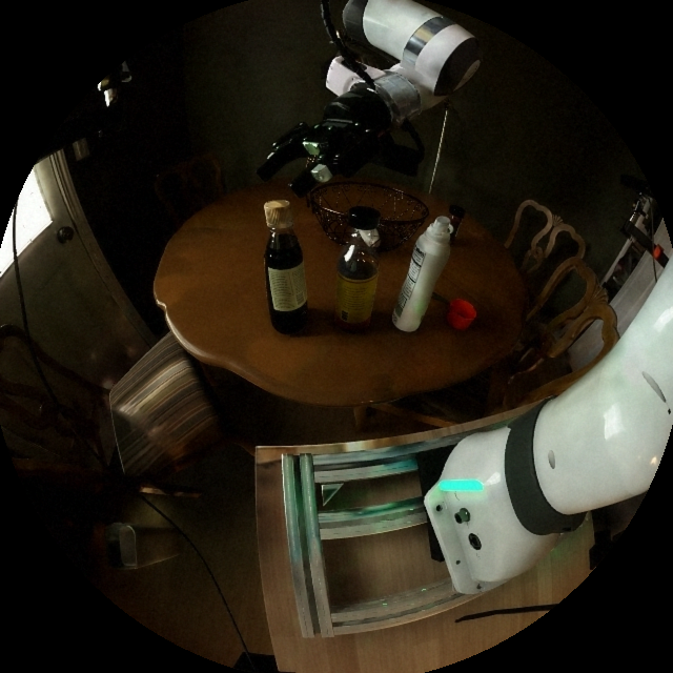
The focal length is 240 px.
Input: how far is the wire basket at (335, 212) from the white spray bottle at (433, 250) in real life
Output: 25.5 centimetres.
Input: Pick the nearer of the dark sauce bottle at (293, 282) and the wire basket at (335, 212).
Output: The dark sauce bottle.
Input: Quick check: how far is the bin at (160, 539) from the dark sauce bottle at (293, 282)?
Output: 107.6 centimetres.
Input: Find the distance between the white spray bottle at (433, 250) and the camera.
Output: 28.5 centimetres.
